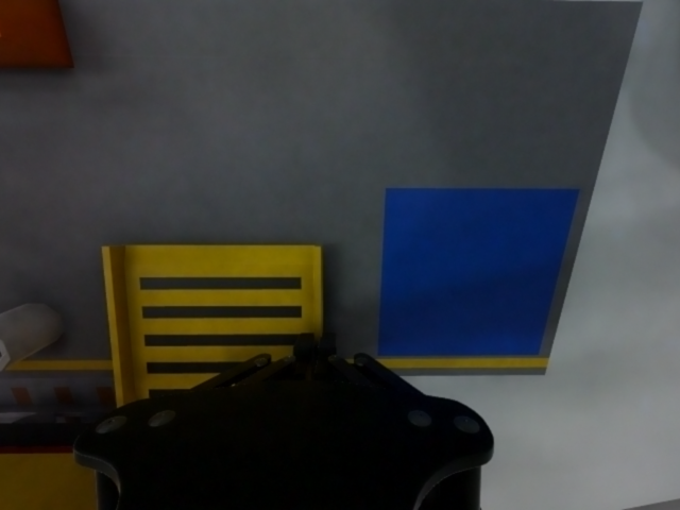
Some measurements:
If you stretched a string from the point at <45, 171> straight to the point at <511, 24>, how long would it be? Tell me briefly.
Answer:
roughly 21.0 centimeters
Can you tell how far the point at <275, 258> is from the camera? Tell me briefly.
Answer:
That's 12.2 centimeters.
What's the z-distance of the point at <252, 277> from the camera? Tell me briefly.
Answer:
I'd say 12.3 centimeters.
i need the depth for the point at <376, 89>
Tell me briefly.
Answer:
It's 10.9 centimeters away.
